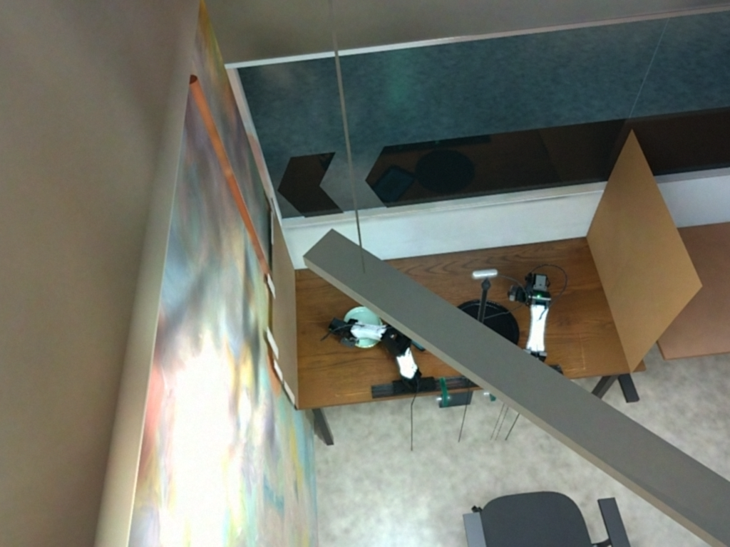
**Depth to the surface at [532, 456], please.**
approx. 3.18 metres

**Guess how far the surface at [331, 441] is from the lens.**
approx. 3.24 metres

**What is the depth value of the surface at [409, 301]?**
approx. 0.94 metres

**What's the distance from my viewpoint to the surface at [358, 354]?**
approx. 2.80 metres

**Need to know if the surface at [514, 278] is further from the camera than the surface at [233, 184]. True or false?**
true

